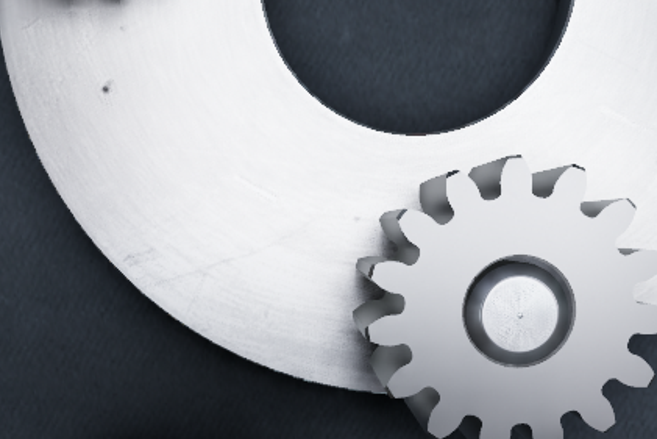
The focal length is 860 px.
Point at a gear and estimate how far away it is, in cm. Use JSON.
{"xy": [412, 324], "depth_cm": 11.8}
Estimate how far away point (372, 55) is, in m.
0.148
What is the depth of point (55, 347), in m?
0.153
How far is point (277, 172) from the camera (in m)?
0.142
